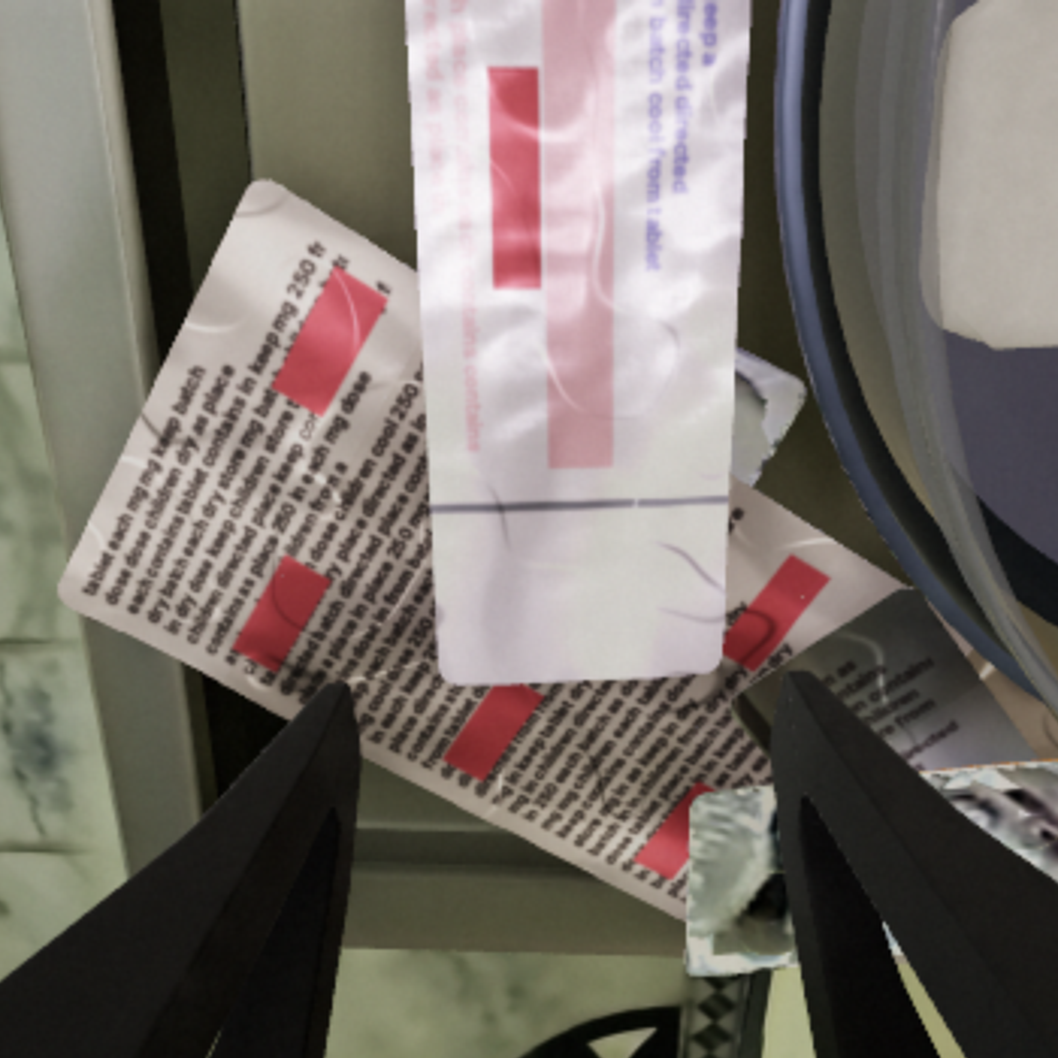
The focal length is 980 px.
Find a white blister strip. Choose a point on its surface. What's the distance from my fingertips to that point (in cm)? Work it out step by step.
Where the fingertips would meet: pixel (564, 711), depth ≈ 12.3 cm
White blister strip: pixel (563, 503), depth ≈ 13.6 cm
Forward = object depth - fingertip depth = 13.6 - 12.3 = 1.3 cm
Right of the fingertips ≈ 0.0 cm
Down from the fingertips ≈ -2.7 cm
Straight-line distance = sqrt(forward^2 + right^2 + down^2) = sqrt(1.3^2 + 0.0^2 + (-2.7)^2) = 3.0 cm
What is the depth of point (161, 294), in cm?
14.3
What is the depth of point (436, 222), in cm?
12.5
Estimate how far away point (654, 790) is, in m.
0.165
